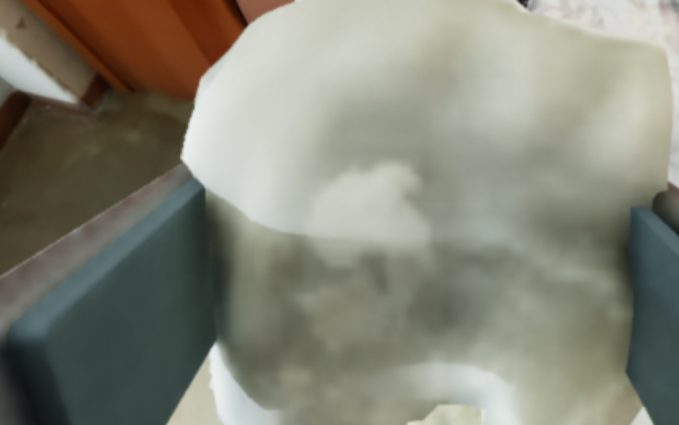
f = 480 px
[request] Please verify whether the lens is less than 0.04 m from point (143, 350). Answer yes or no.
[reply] no
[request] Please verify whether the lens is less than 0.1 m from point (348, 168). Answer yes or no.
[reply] yes
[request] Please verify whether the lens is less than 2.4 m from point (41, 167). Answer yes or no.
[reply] yes
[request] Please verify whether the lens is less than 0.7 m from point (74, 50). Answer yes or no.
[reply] no
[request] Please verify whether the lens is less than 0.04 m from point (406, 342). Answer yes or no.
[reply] no
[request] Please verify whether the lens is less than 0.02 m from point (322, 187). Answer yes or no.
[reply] no
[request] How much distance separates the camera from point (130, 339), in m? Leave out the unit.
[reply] 0.052
